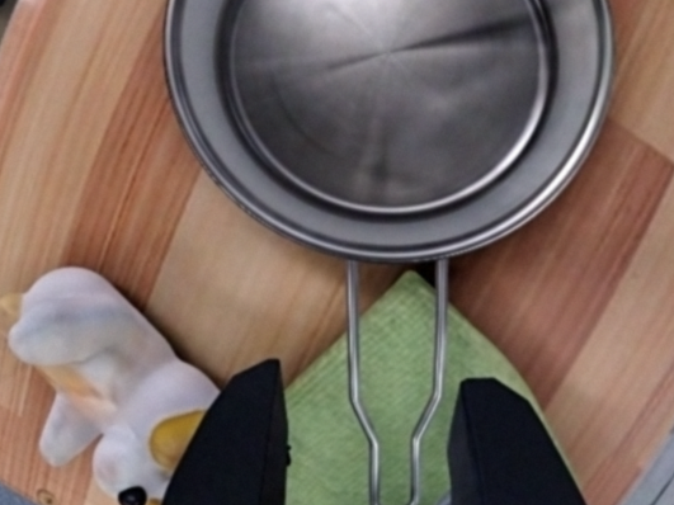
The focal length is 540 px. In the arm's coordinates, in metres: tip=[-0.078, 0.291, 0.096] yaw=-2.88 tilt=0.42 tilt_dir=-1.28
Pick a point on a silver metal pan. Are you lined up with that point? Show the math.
Silver metal pan: at (469, 41)
Going straight down, the gripper lands at: (365, 344)
Gap right in the picture ≈ 0.026 m
Gap up in the picture ≈ 0.078 m
Picture right, in the arm's axes = (cos(yaw), sin(yaw)) = (cos(-2.88), sin(-2.88)) = (-0.966, -0.259)
Picture up, in the arm's axes = (-sin(yaw), cos(yaw)) = (0.259, -0.966)
Move = gap right × picture right + gap up × picture up = 0.026 × (-0.966, -0.259) + 0.078 × (0.259, -0.966) = (-0.005, -0.082) m
Goal = tip + move = (-0.078, 0.291) + (-0.005, -0.082) = (-0.083, 0.209) m
Length of the move = √((-0.005)² + (-0.082)²) = 0.082 m
Lined up (within 0.02 m)? 0.082 ≥ 0.02, so no
